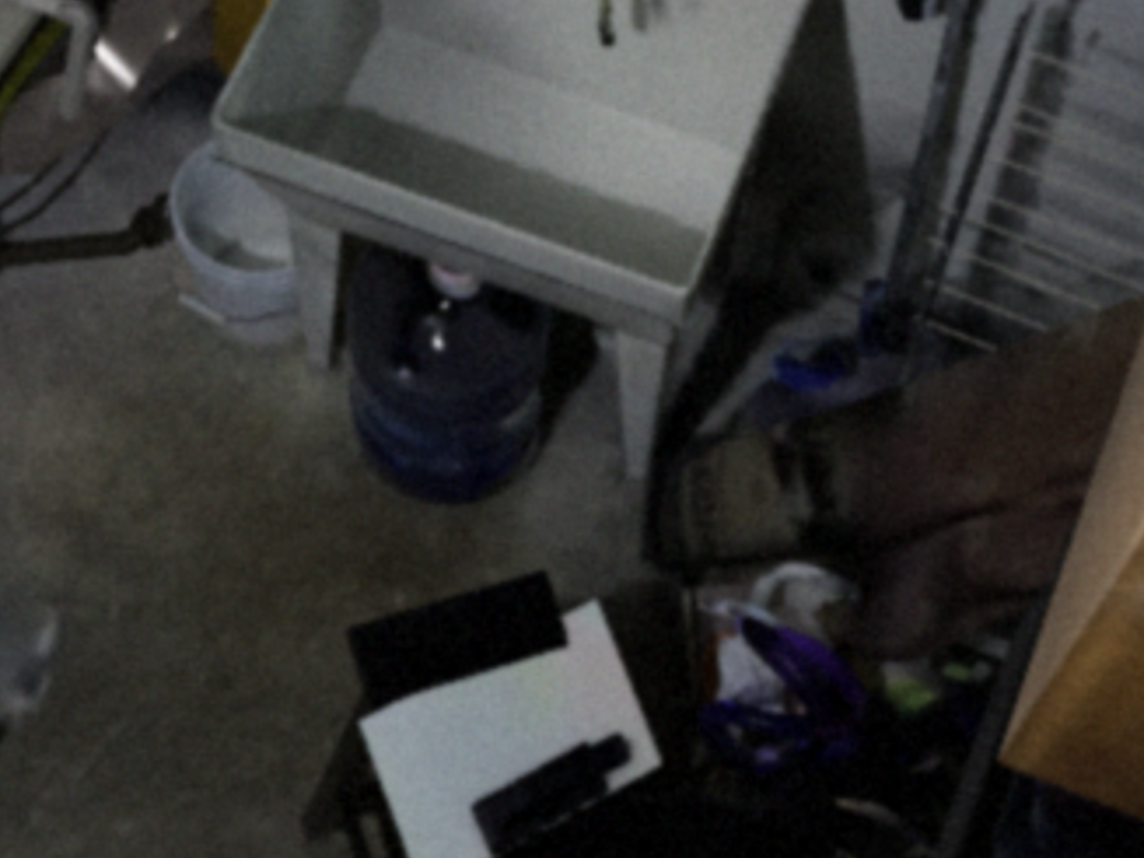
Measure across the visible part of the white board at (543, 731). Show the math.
Physical size ≈ 29.4 cm
Edge pixels: (392, 808), (632, 686)
Apparent size = √((632 − 392)² + (808 − 686)²) = 269 px
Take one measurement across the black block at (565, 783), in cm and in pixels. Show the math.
Physical size ≈ 17.9 cm
Edge pixels: (480, 832), (625, 749)
Apparent size = √((625 − 480)² + (832 − 749)²) = 167 px
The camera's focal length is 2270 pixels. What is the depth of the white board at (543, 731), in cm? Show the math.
Depth = focal length × physical size ÷ apparent size = 2270 × 29.4 ÷ 269 = 248.1 cm
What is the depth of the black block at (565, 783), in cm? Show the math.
Depth = focal length × physical size ÷ apparent size = 2270 × 17.9 ÷ 167 = 243.3 cm
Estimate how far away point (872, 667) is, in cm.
308.6
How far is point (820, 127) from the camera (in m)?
3.131
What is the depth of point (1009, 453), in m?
2.863
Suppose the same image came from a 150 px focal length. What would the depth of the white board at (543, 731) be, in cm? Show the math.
Depth = focal length × physical size ÷ apparent size = 150 × 29.4 ÷ 269 = 16.4 cm
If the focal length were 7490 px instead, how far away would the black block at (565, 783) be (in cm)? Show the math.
Depth = focal length × physical size ÷ apparent size = 7490 × 17.9 ÷ 167 = 802.8 cm
